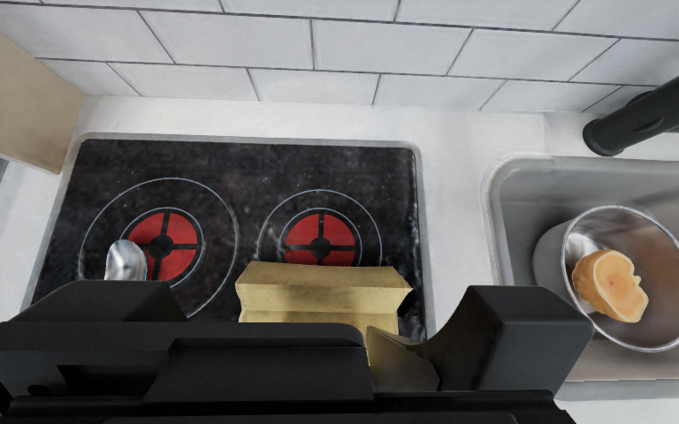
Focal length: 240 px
| range to the orange food at pixel (610, 279) | 21 cm. |
| depth to pixel (478, 4) | 13 cm. |
| pixel (492, 142) or pixel (530, 259) in front | Pixel (492, 142). |
| pixel (429, 239) depth | 19 cm. |
| camera range to pixel (23, 266) | 17 cm. |
| depth reading for pixel (335, 98) | 21 cm. |
| est. distance pixel (335, 98) to the orange food at pixel (610, 279) | 29 cm. |
| pixel (225, 235) camera depth | 18 cm. |
